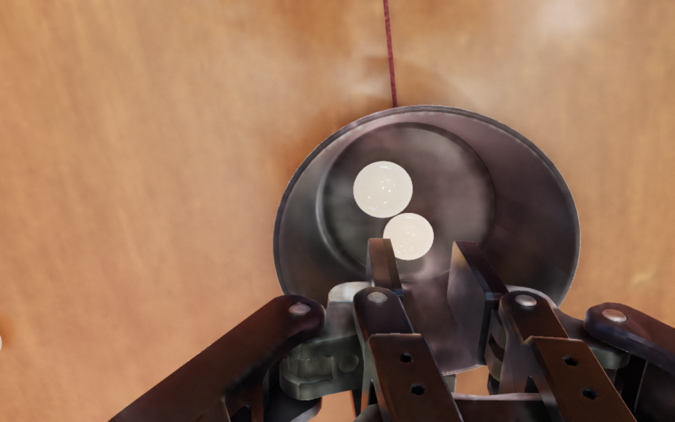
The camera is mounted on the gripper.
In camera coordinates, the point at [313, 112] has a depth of 182 mm.
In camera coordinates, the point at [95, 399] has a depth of 221 mm.
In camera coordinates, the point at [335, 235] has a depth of 195 mm.
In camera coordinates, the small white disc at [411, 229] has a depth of 187 mm.
